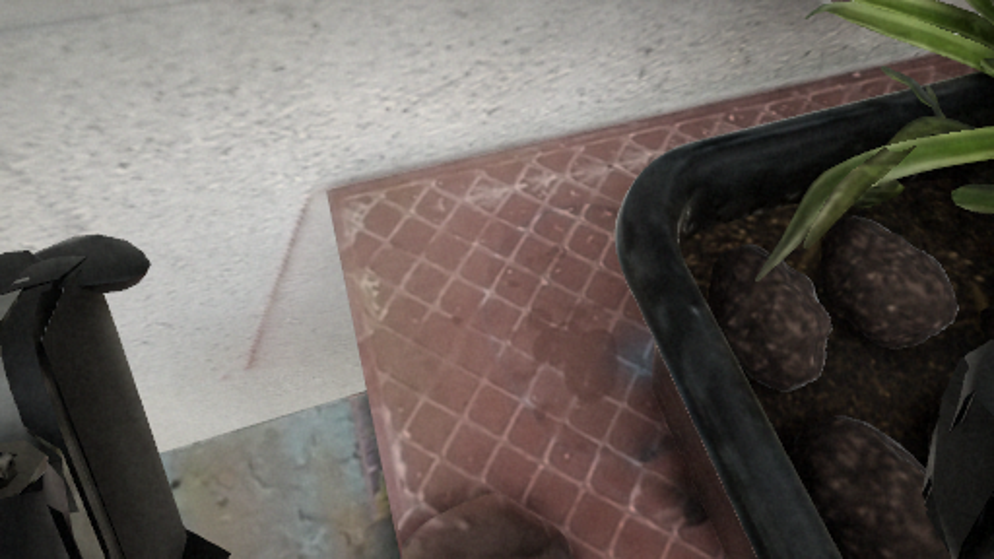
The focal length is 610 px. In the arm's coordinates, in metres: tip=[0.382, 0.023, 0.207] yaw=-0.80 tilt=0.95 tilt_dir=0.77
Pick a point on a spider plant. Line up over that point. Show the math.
Spider plant: at (969, 195)
Going straight down, the gripper lands at: (512, 495)
Gap right in the image ≈ 0.164 m
Gap up in the image ≈ 0.087 m
Image right, in the arm's axes = (cos(yaw), sin(yaw)) = (cos(-0.80), sin(-0.80)) = (0.697, -0.717)
Image up, in the arm's axes = (-sin(yaw), cos(yaw)) = (0.717, 0.697)
Move = gap right · image right + gap up · image up = 0.164 · (0.697, -0.717) + 0.087 · (0.717, 0.697) = (0.177, -0.057) m
Target = tip + move = (0.382, 0.023) + (0.177, -0.057) = (0.559, -0.034) m
Length of the move = √(0.177² + (-0.057)²) = 0.186 m
Lined up before moving (within 0.02 m)? 0.186 ≥ 0.02, so no
